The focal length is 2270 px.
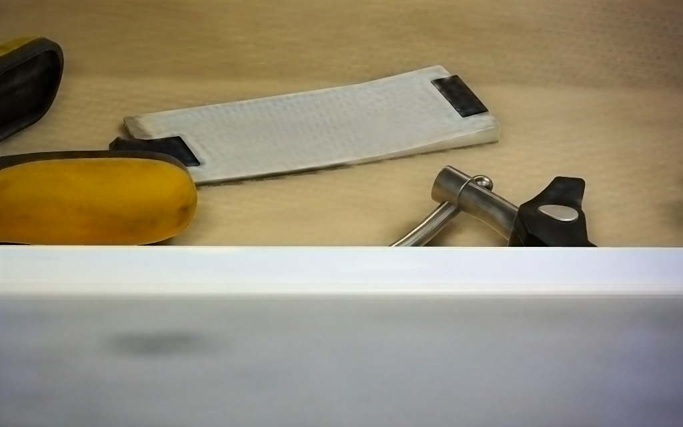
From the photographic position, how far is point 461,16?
2.577ft

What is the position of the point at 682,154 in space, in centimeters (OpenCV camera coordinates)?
(10.9, -1.9, 72.7)

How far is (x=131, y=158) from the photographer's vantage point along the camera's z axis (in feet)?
2.090

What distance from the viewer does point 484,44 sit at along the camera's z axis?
0.771 metres

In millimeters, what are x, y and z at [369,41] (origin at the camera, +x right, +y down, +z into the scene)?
(9, -58, 763)

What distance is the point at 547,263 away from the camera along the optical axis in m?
0.486

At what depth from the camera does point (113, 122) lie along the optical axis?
0.702 metres

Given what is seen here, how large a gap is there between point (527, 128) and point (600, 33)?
0.244 ft

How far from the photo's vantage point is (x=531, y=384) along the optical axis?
492mm

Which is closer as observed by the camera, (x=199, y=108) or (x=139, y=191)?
(x=139, y=191)

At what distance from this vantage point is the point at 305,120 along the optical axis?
0.712 m

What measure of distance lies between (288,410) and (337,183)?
0.688 feet

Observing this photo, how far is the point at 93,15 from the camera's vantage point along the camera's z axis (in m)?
0.755

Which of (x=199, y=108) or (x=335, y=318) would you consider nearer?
(x=335, y=318)

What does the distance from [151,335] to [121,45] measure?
28.7cm

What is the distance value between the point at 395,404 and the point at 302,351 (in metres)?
0.026

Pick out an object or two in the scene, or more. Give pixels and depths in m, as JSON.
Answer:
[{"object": "white rectangular strip", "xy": [446, 104], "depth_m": 0.725}]
